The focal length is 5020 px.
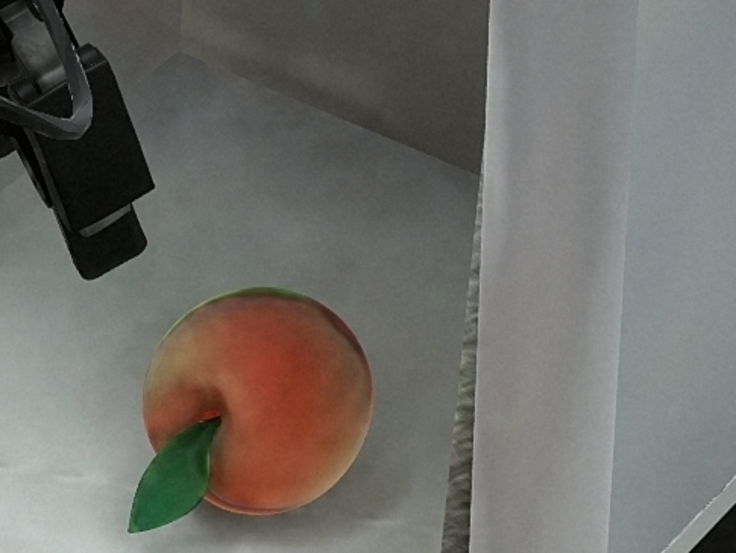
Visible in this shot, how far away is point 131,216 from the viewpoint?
4.785ft

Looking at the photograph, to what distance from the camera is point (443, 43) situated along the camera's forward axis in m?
1.858

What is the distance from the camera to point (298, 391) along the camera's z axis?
1667mm

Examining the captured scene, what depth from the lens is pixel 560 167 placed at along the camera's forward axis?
1.139 metres

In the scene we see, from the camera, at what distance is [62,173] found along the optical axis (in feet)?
4.579

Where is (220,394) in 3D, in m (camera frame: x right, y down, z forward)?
(-0.049, 0.039, 1.671)

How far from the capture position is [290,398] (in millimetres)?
1666

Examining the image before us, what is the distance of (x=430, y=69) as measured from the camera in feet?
6.127

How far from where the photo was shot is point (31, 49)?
1.387m
